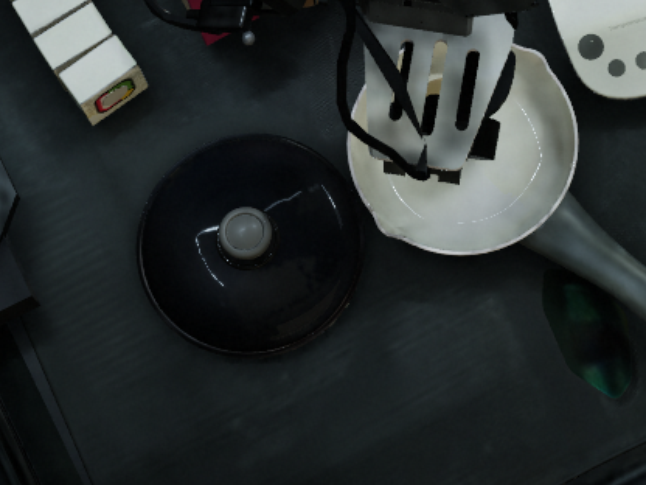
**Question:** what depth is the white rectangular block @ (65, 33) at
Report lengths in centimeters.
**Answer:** 117.9 centimeters

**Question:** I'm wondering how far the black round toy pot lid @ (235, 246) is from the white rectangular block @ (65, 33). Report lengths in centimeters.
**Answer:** 14.3 centimeters

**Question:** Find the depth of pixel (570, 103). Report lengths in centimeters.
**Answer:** 115.4 centimeters

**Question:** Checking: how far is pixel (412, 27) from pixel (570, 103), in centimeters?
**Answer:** 17.2 centimeters

